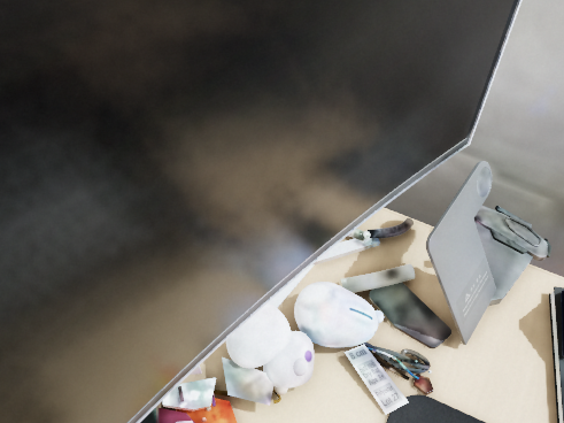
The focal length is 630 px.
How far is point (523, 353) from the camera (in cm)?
58.2
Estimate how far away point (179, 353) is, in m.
0.424
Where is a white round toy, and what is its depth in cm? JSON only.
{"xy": [249, 343], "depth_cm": 51.8}
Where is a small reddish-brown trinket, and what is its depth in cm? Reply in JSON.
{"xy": [419, 384], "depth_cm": 55.5}
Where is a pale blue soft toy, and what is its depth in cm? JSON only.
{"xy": [349, 316], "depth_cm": 55.0}
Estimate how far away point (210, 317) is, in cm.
42.9
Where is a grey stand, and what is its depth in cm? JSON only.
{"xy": [474, 231], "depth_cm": 55.4}
